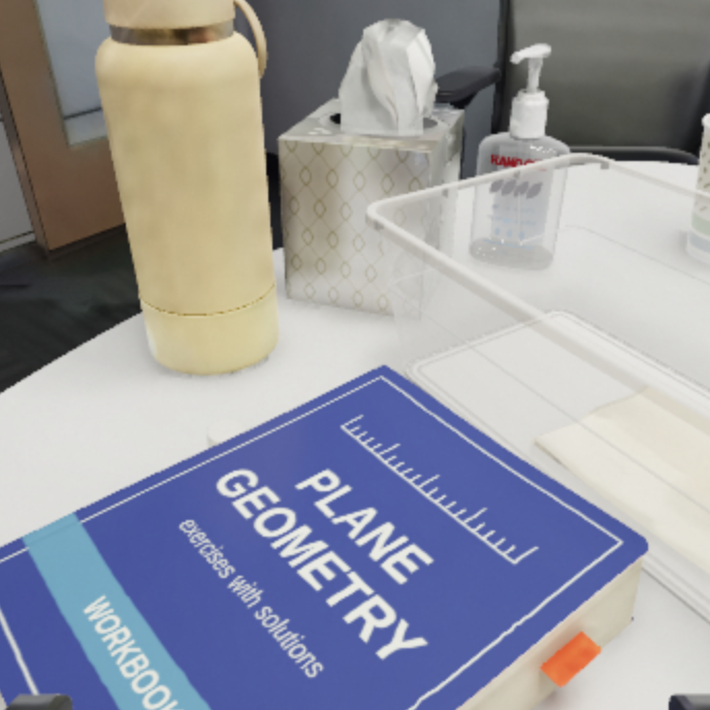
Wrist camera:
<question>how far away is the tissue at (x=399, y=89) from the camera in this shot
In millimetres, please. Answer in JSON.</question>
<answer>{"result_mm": 528}</answer>
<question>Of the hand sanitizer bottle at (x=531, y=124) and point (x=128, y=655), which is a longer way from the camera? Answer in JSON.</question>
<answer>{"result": "hand sanitizer bottle at (x=531, y=124)"}</answer>
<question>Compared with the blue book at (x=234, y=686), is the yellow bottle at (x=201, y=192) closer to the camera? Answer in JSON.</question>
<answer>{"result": false}</answer>
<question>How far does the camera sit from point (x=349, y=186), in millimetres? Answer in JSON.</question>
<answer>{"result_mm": 516}</answer>
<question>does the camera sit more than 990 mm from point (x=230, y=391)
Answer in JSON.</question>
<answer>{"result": false}</answer>
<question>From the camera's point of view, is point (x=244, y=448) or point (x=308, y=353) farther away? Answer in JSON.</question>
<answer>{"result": "point (x=308, y=353)"}</answer>
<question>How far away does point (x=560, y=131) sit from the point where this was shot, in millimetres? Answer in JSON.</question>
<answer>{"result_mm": 1568}</answer>
